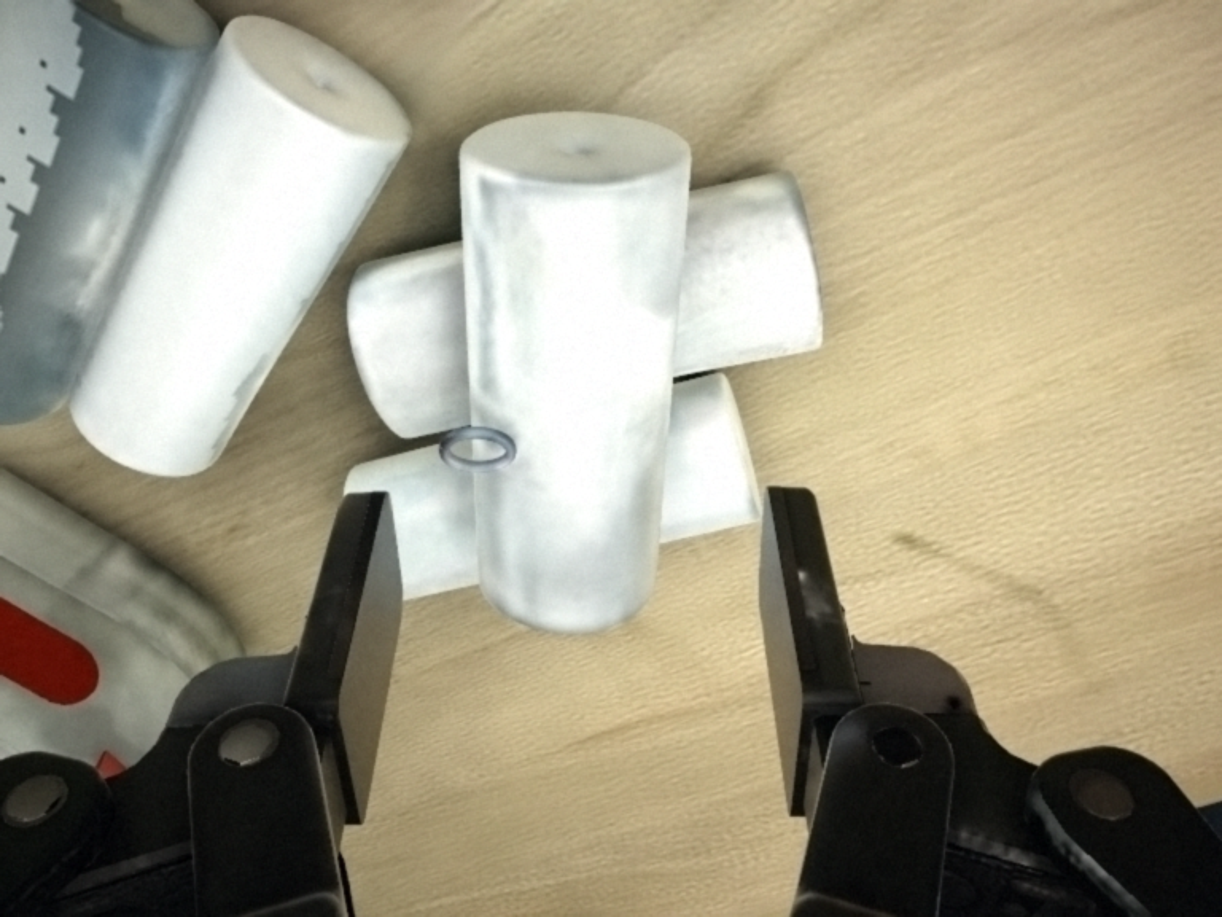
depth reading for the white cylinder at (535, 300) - 15.4 centimeters
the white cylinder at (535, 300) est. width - 3.1 centimeters
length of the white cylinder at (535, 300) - 8.3 centimeters
